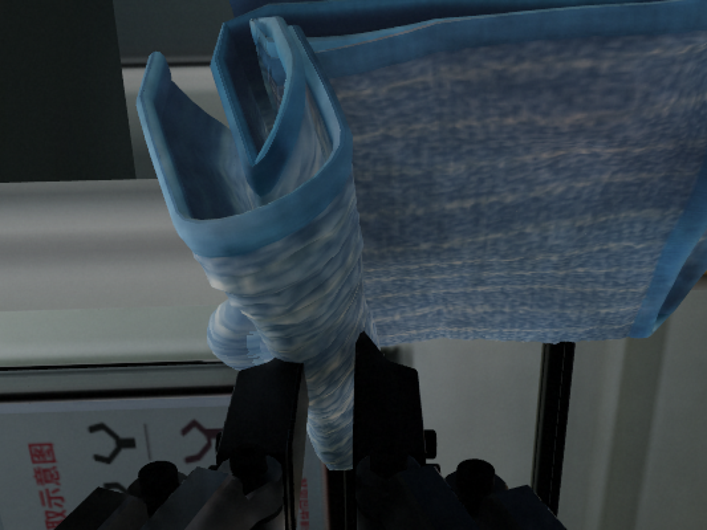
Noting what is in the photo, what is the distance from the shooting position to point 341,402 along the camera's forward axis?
0.641ft

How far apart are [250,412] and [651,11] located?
91 millimetres

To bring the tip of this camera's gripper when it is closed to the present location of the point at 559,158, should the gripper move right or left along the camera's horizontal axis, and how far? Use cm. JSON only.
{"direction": "right", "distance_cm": 4.5}

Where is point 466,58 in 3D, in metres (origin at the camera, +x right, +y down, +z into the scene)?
(0.019, -0.034, 0.148)

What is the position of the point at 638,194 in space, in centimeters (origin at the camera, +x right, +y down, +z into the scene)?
(6.0, -1.5, 18.7)

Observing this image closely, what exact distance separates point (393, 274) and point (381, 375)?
65 millimetres

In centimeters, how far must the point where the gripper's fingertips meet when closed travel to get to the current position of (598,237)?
6.4

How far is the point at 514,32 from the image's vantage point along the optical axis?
0.139 meters

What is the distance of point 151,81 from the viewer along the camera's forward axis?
0.491 feet

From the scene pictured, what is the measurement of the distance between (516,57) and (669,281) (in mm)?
104

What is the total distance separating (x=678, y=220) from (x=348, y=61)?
0.092m

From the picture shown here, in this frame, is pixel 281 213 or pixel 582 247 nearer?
pixel 281 213

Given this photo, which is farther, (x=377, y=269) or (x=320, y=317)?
(x=377, y=269)

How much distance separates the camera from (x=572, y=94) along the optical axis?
152mm

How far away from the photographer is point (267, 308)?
0.494ft

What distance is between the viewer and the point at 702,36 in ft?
0.453

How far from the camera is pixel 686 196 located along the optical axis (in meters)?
0.187

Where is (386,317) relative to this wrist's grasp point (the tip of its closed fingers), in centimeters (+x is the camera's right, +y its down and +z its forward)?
(1.3, 0.1, 4.8)

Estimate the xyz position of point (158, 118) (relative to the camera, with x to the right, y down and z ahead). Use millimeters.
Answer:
(-33, -25, 149)

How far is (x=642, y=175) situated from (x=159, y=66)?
0.098 m

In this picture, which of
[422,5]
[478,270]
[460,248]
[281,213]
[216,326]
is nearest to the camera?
[281,213]

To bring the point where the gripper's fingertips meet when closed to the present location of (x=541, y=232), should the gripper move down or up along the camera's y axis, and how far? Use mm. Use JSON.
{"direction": "up", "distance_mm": 21}

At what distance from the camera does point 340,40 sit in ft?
0.474

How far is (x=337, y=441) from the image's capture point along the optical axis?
225mm

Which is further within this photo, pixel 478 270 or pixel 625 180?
pixel 478 270

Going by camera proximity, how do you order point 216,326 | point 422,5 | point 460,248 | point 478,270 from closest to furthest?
1. point 422,5
2. point 216,326
3. point 460,248
4. point 478,270

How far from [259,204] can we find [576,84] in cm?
5.7
